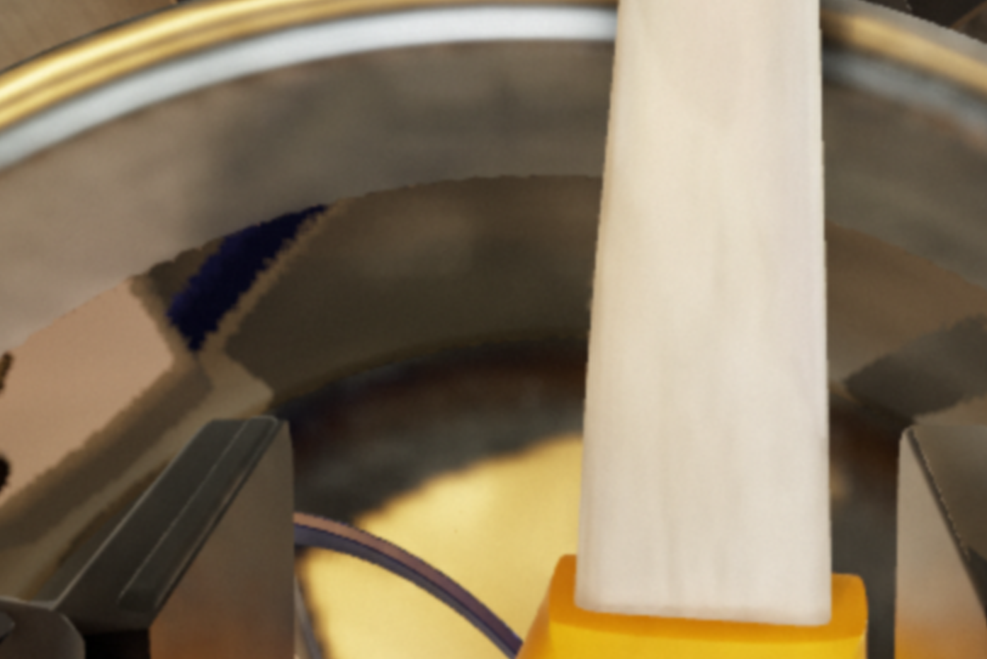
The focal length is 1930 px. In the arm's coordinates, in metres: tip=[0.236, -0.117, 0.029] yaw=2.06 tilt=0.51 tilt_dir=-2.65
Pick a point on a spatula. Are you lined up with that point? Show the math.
Spatula: at (711, 181)
Going straight down, the gripper lands at: (608, 582)
Offset right in the image ≈ 0.007 m
Offset up in the image ≈ 0.027 m
Image right, in the arm's axes = (cos(yaw), sin(yaw)) = (cos(2.06), sin(2.06)) = (-0.470, 0.883)
Image up, in the arm's axes = (-sin(yaw), cos(yaw)) = (-0.883, -0.470)
Move = offset right × image right + offset up × image up = 0.007 × (-0.470, 0.883) + 0.027 × (-0.883, -0.470) = (-0.027, -0.007) m
New position = tip + move = (0.236, -0.117) + (-0.027, -0.007) = (0.209, -0.124) m
Distance to move = √((-0.027)² + (-0.007)²) = 0.028 m
Lined up (within 0.02 m)? 0.028 ≥ 0.02, so no
